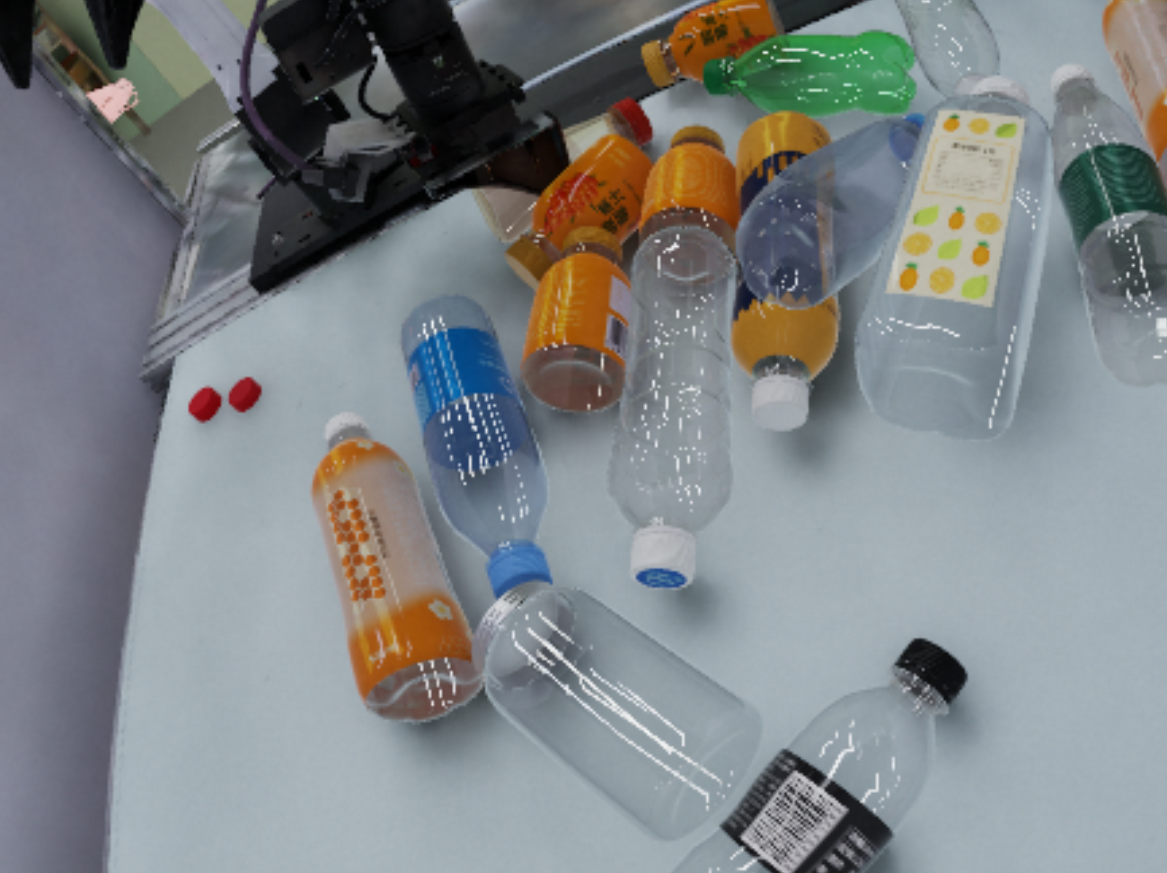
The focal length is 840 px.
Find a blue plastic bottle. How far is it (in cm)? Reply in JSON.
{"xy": [499, 497], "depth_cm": 43.5}
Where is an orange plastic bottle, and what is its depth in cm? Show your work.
Location: (570, 305)
Edge pixels: (528, 321), (627, 329)
Size in pixels = sqrt((627 - 528)^2 + (329 - 321)^2) = 99 px
True size: about 5.9 cm
Distance = focal length * true size / size in pixels = 840 * 5.9 / 99 = 50.1 cm
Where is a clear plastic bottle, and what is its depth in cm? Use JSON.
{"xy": [853, 219], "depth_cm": 37.2}
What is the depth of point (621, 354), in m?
0.472
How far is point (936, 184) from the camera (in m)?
0.374
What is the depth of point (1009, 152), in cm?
36.6
